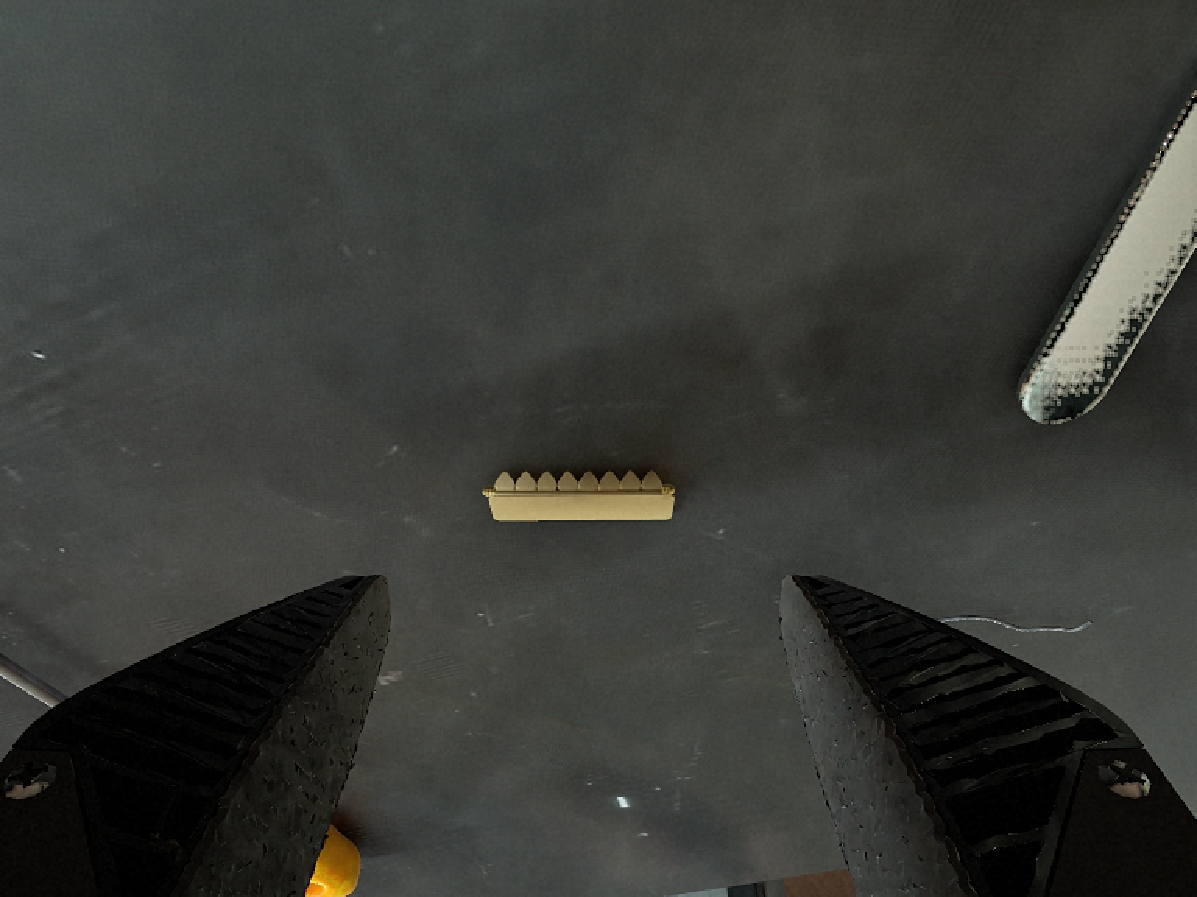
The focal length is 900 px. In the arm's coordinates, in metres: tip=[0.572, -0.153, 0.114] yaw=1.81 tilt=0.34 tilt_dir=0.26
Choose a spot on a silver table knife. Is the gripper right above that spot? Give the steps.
Silver table knife: at (1079, 329)
Going straight down, the gripper lands at: (585, 491)
Error right in the image ≈ 0.077 m
Error up in the image ≈ 0.037 m
Image right, in the arm's axes = (cos(yaw), sin(yaw)) = (cos(1.81), sin(1.81)) = (-0.237, 0.972)
Image up, in the arm's axes = (-sin(yaw), cos(yaw)) = (-0.972, -0.237)
Move = error right × image right + error up × image up = 0.077 × (-0.237, 0.972) + 0.037 × (-0.972, -0.237) = (-0.054, 0.066) m
Target = tip + move = (0.572, -0.153) + (-0.054, 0.066) = (0.518, -0.087) m
Distance to move = √((-0.054)² + 0.066²) = 0.085 m
Lined up (within 0.02 m)? 0.085 ≥ 0.02, so no
